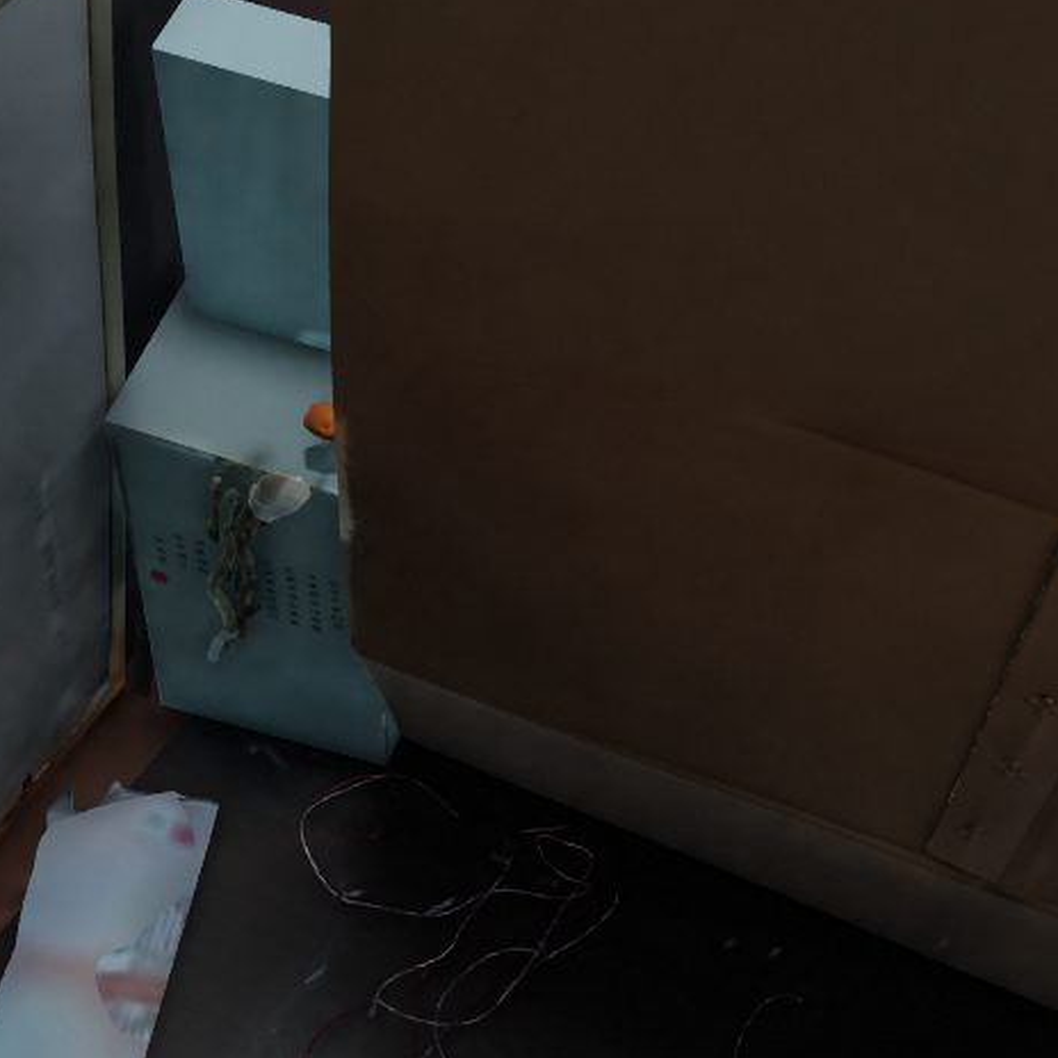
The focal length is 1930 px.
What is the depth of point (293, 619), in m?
1.067
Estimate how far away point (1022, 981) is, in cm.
111.3
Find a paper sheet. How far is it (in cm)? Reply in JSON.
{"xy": [92, 963], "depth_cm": 105.7}
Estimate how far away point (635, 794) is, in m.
1.077
